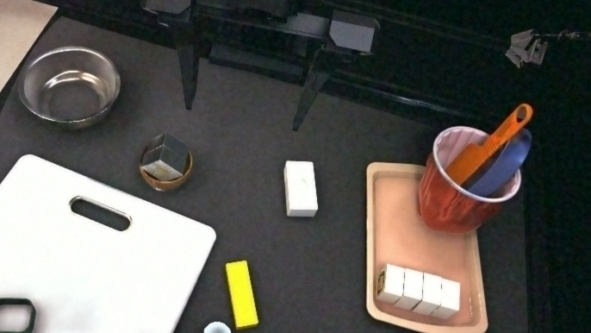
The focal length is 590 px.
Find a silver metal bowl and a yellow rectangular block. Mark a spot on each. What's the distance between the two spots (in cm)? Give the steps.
Silver metal bowl: at (81, 60), depth ≈ 81.8 cm
Yellow rectangular block: at (243, 304), depth ≈ 66.4 cm
Offset in the image plane ≈ 37.2 cm
Depth offset = 81.8 - 66.4 = 15.4 cm
Straight-line distance = √(offset in the image plane² + depth offset²) = √(37.2² + 15.4²) = 40.3 cm
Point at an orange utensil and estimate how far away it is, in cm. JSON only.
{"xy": [469, 162], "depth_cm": 71.8}
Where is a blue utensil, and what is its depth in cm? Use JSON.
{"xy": [507, 164], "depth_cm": 68.1}
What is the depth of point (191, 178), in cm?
76.2
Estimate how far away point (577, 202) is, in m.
0.72
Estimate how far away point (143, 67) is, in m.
0.86
